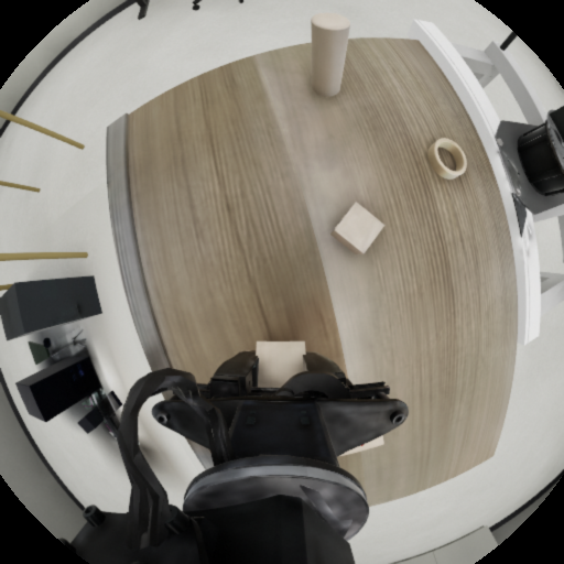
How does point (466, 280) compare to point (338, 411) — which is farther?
point (466, 280)

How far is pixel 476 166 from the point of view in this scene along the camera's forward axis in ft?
0.56

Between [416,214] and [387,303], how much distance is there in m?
0.09

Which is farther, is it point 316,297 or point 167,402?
point 316,297

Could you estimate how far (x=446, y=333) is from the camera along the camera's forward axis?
191mm

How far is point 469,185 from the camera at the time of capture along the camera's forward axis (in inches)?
6.87

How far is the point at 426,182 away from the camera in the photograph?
18.1cm

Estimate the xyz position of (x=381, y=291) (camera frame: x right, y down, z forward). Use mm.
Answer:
(88, 8, 195)

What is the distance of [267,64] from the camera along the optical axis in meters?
0.18

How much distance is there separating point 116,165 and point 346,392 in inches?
12.27

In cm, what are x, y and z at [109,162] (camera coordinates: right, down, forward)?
(-21.1, -14.6, 20.7)

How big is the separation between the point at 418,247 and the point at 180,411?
0.703ft

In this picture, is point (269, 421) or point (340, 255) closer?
point (269, 421)

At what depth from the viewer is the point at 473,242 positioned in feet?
0.59

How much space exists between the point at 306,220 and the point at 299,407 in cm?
15.8

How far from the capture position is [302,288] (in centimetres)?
20.2

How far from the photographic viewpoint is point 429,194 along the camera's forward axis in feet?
0.60
